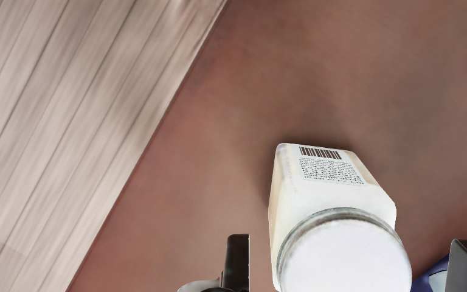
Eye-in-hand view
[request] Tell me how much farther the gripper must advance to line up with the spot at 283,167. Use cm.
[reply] about 5.5 centimetres
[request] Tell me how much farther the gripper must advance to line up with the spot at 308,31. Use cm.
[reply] about 10.1 centimetres
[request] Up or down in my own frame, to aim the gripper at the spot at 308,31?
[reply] up
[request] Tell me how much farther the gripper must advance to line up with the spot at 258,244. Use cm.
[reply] about 9.9 centimetres
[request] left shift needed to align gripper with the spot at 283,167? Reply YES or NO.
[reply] YES
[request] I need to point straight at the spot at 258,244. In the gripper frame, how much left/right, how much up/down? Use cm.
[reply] 2.7 centimetres left, 4.4 centimetres down
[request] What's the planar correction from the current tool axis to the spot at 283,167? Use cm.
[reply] 1.7 centimetres left, 1.3 centimetres up
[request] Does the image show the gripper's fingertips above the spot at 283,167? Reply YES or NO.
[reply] NO
